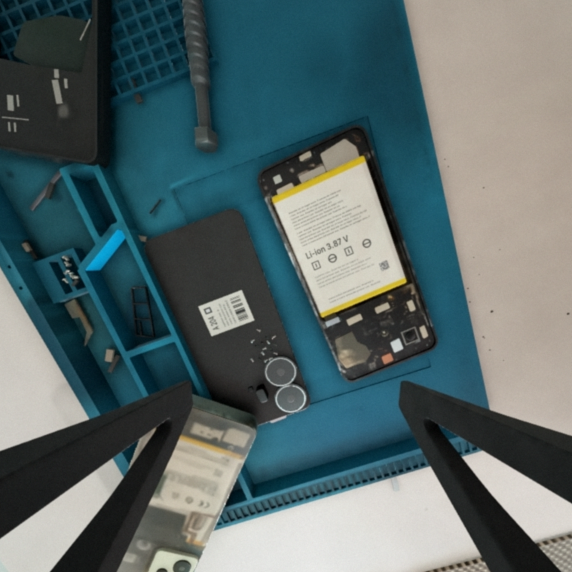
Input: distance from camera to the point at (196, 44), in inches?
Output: 3.9 inches
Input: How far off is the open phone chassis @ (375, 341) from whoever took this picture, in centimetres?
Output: 12.7 centimetres
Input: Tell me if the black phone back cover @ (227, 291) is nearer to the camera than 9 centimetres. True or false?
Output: false
